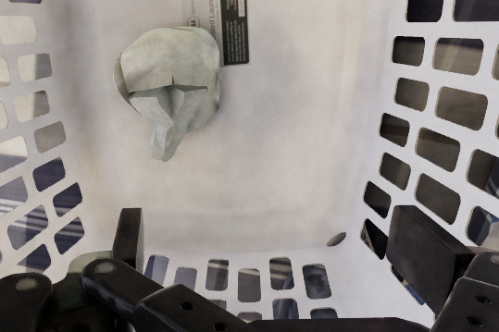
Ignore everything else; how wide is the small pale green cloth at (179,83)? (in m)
About 0.087 metres
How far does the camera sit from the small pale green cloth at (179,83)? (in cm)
About 39.1 centimetres
